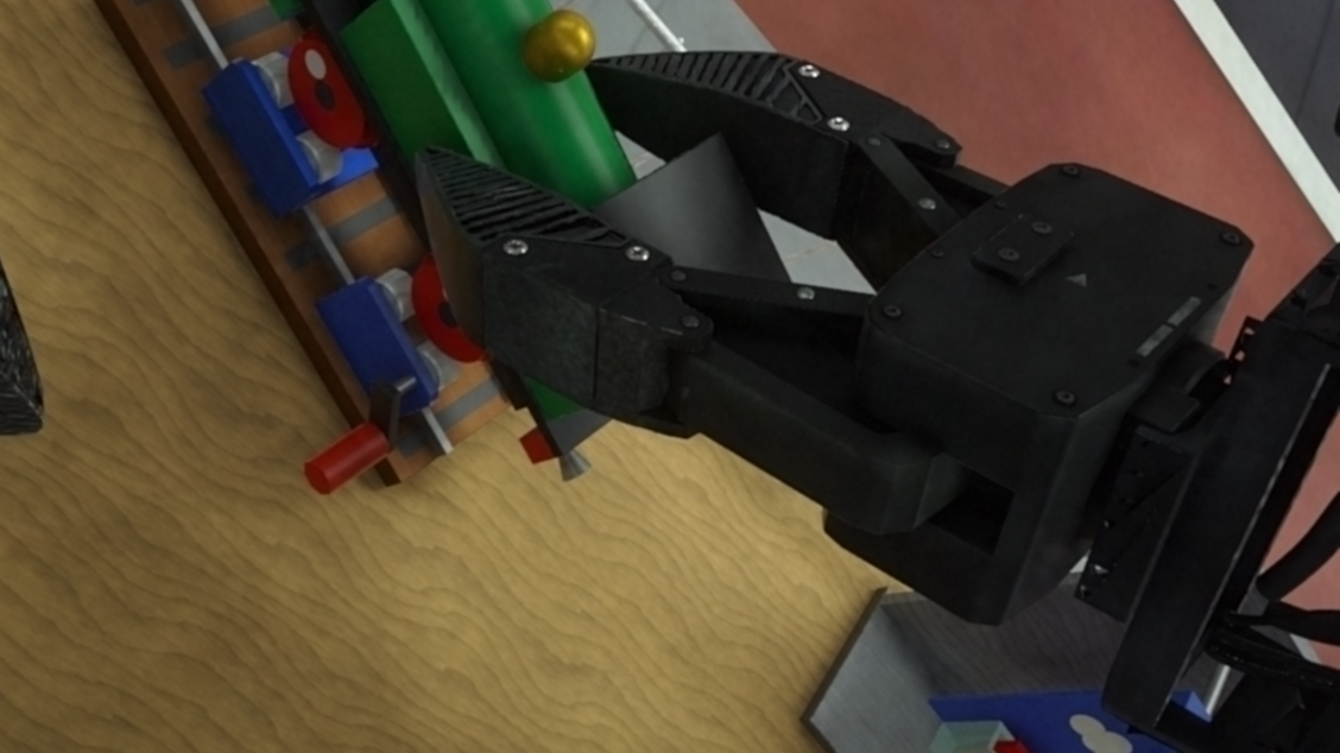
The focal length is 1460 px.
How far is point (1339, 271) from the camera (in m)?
0.242
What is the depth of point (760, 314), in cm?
29.0
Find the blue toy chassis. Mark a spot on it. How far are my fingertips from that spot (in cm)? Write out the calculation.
Where the fingertips would meet: at (39, 654), depth ≈ 19.7 cm
Blue toy chassis: at (311, 163), depth ≈ 37.9 cm
Ahead = object depth − fingertip depth = 37.9 − 19.7 = 18.2 cm
Right of the fingertips ≈ 0.3 cm
Down from the fingertips ≈ -11.8 cm
Total distance = √(ahead² + right² + down²) = √(18.2² + 0.3² + (-11.8)²) = 21.7 cm
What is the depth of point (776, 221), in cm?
189.3
